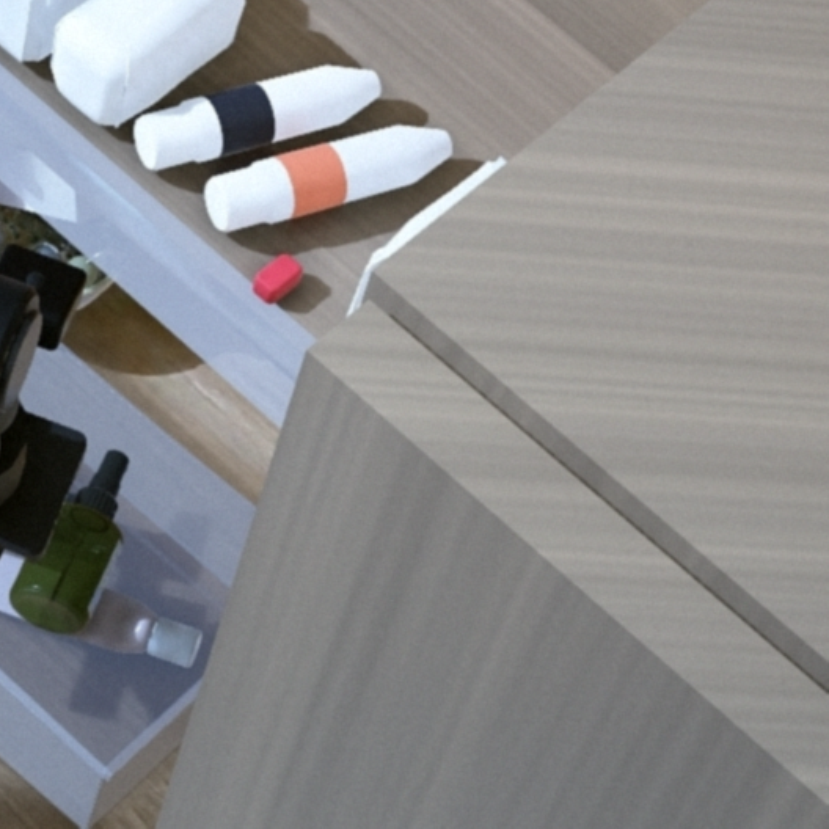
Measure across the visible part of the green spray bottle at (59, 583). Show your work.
Real span ≈ 6.6 cm
Edge pixels: (39, 627), (94, 510)
Span in the image = √((94 − 39)² + (627 − 510)²) = 129 px
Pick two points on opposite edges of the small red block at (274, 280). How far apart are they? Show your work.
Real span ≈ 2.2 cm
Edge pixels: (259, 297), (295, 260)
Span in the image = √((295 − 259)² + (297 − 260)²) = 52 px
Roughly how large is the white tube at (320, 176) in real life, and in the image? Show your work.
Real span ≈ 11.2 cm
Edge pixels: (207, 208), (450, 140)
Span in the image = √((450 − 207)² + (208 − 140)²) = 252 px
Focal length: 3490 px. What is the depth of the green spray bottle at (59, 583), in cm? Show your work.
Depth = focal length × real span ÷ span in the image = 3490 × 6.6 ÷ 129 = 178.6 cm
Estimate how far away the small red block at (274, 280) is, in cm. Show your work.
Depth = focal length × real span ÷ span in the image = 3490 × 2.2 ÷ 52 = 147.7 cm
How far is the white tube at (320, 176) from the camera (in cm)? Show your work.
Depth = focal length × real span ÷ span in the image = 3490 × 11.2 ÷ 252 = 155.1 cm
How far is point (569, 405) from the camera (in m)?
0.66
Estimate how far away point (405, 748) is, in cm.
71.7
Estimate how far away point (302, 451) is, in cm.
68.0
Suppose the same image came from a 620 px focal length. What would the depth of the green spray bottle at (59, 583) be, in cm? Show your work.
Depth = focal length × real span ÷ span in the image = 620 × 6.6 ÷ 129 = 31.7 cm
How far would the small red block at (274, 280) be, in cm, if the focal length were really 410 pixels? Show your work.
Depth = focal length × real span ÷ span in the image = 410 × 2.2 ÷ 52 = 17.3 cm
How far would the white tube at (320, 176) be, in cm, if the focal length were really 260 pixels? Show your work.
Depth = focal length × real span ÷ span in the image = 260 × 11.2 ÷ 252 = 11.6 cm
